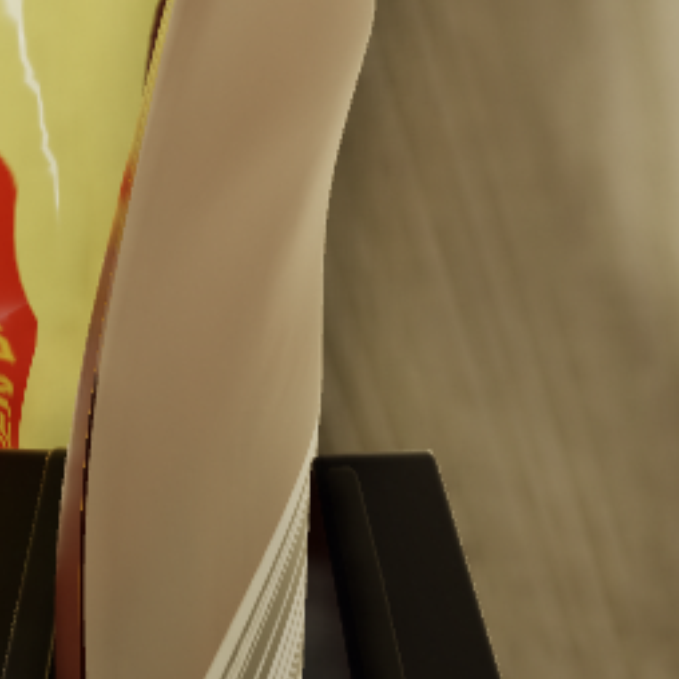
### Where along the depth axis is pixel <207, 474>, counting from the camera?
Approx. 92 mm

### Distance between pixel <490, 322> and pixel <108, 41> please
Approx. 50 mm

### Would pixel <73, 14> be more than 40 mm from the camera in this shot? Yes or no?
Yes

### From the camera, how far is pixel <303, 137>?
Approx. 92 mm

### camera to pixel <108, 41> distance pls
Approx. 83 mm

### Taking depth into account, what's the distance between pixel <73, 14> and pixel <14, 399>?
Approx. 29 mm

